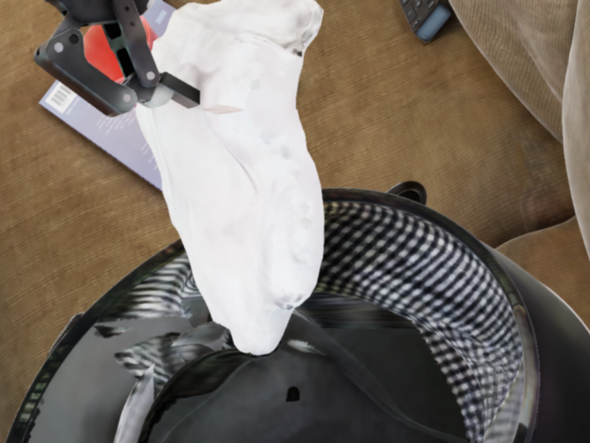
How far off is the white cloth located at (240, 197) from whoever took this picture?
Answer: 111.0 centimetres, roughly.
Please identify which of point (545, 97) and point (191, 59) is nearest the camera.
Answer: The closer one is point (191, 59).
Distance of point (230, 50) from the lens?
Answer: About 107.5 centimetres.
